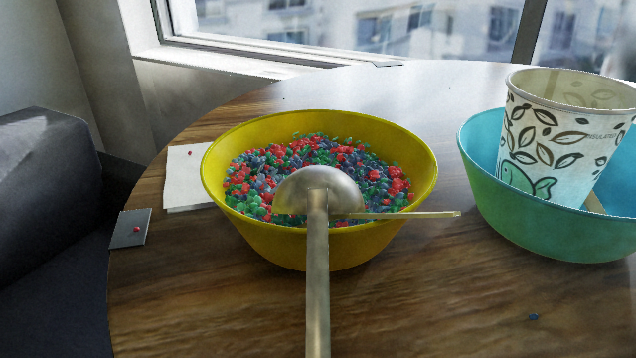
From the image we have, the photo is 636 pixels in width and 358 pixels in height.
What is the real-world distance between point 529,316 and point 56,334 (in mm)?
1181

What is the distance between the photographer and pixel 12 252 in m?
1.18

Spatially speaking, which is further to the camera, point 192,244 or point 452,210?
point 452,210

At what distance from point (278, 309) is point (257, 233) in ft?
0.18

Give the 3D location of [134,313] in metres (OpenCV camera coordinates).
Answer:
(-0.121, 0.089, 0.273)

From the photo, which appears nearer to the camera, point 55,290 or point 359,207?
point 359,207

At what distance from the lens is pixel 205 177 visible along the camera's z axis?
29.2cm

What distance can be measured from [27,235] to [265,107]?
1.05m

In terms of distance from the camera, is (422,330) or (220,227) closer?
(422,330)

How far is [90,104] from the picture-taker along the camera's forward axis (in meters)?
1.75

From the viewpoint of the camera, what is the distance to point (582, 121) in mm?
260

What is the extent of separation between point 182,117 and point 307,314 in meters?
1.45

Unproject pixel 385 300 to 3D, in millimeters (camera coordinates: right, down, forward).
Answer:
(46, 83, 282)

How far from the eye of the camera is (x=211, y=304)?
279mm

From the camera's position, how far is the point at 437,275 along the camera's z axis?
0.986 ft

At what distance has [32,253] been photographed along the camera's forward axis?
124.1 centimetres

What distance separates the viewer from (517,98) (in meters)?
0.28
